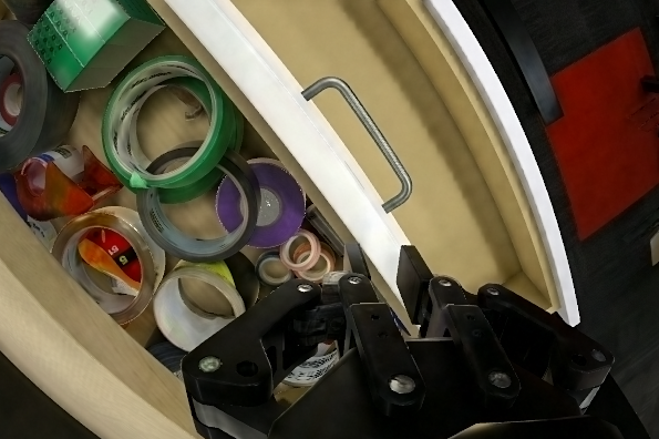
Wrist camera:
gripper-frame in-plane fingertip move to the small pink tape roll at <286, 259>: 55 millimeters left, 53 millimeters down
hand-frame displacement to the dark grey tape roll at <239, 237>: 88 millimeters left, 22 millimeters down, 90 millimeters forward
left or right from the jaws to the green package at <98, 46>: left
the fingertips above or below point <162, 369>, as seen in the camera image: above
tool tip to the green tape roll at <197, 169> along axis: 58 millimeters
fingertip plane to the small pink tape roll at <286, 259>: 118 millimeters
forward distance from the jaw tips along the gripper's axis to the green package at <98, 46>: 67 millimeters
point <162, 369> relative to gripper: 138 millimeters left, 93 millimeters down, 17 millimeters forward
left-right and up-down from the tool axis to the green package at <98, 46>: 179 millimeters left, 130 millimeters up
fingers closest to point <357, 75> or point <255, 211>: point <255, 211>
